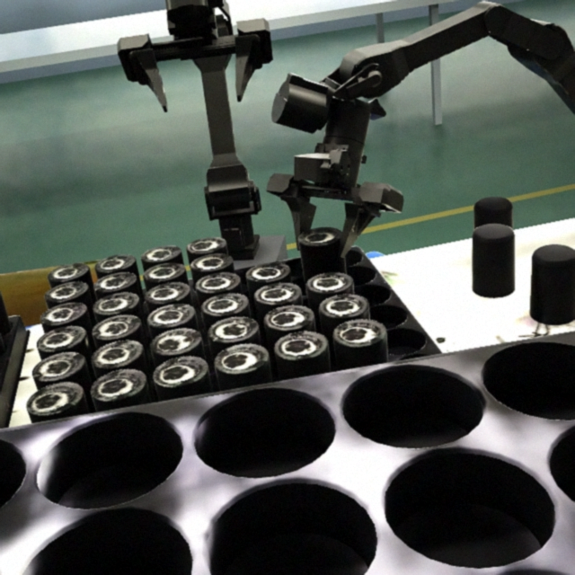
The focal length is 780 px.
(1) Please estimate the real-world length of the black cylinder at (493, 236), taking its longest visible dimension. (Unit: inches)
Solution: 4.2 inches
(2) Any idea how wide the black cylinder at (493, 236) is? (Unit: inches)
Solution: 2.3 inches
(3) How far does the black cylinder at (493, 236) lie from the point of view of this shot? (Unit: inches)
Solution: 42.4 inches
